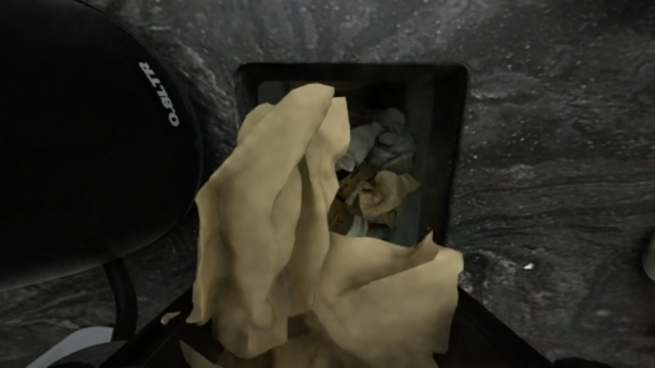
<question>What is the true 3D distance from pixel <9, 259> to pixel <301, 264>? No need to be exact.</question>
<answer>Approximately 10 centimeters</answer>
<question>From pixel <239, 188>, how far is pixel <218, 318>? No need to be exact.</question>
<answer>Approximately 4 centimeters</answer>
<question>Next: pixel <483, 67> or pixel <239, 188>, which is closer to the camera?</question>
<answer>Pixel <239, 188></answer>
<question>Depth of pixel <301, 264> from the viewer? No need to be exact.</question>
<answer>Approximately 7 centimeters</answer>
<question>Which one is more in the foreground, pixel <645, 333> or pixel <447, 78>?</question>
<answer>Pixel <447, 78></answer>
